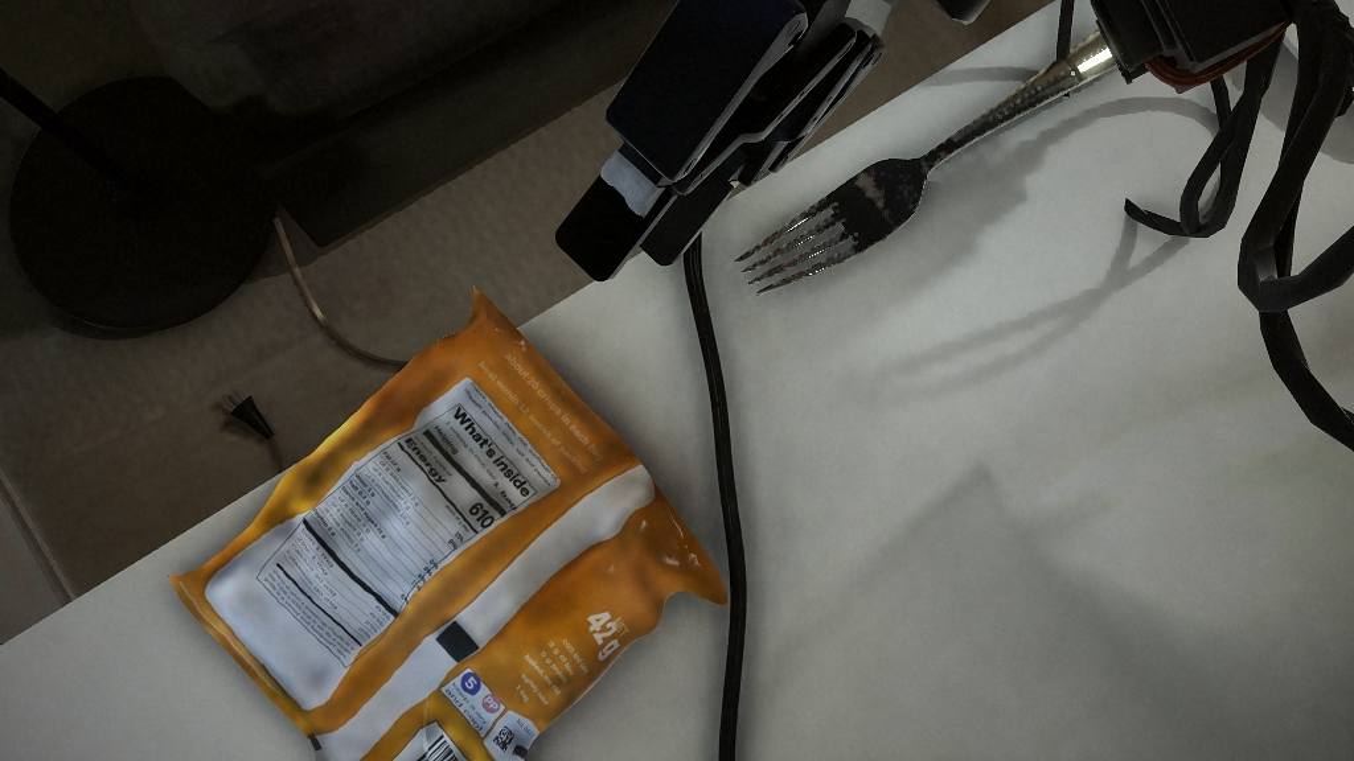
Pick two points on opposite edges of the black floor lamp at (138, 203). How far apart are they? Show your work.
Actual size ~ 25.1 cm
Edges: (9, 197), (276, 210)
Size in the image = sqrt((276 - 9)**2 + (210 - 197)**2) = 267 px
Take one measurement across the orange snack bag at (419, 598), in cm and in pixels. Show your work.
Actual size ~ 14.8 cm
Edges: (285, 713), (616, 432)
Size in the image = sqrt((616 - 285)**2 + (713 - 432)**2) = 434 px
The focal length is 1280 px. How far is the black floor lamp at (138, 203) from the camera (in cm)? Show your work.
Distance from the camera = focal length * actual size / size in the image = 1280 * 25.1 / 267 = 120.3 cm
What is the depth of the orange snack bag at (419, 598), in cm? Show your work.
Distance from the camera = focal length * actual size / size in the image = 1280 * 14.8 / 434 = 43.6 cm
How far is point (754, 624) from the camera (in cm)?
45.2
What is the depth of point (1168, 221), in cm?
46.5
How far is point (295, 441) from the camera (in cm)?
120.9
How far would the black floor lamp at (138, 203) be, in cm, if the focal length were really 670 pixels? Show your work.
Distance from the camera = focal length * actual size / size in the image = 670 * 25.1 / 267 = 63.0 cm
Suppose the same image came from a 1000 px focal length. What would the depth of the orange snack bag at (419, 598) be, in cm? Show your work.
Distance from the camera = focal length * actual size / size in the image = 1000 * 14.8 / 434 = 34.1 cm
